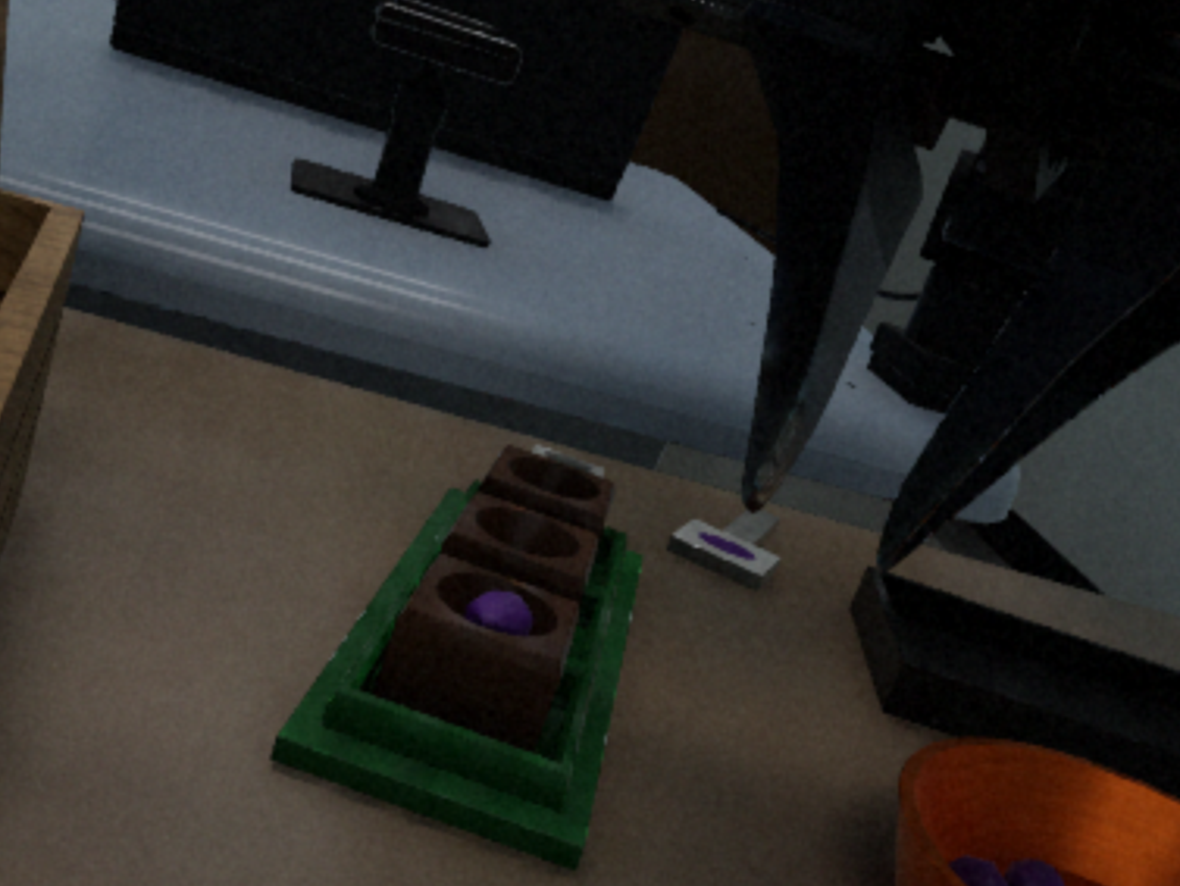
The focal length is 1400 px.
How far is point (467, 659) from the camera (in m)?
0.240
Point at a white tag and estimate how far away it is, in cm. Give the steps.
Position in the image: (730, 552)
Edge pixels: (691, 519), (778, 559)
Size in pixels = √((778 - 691)² + (559 - 519)²) = 96 px
Real size ≈ 2.8 cm
Distance from the camera = focal length × real size / size in pixels = 1400 × 2.8 / 96 = 40.8 cm
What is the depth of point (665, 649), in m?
0.329
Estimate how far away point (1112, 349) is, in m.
0.256
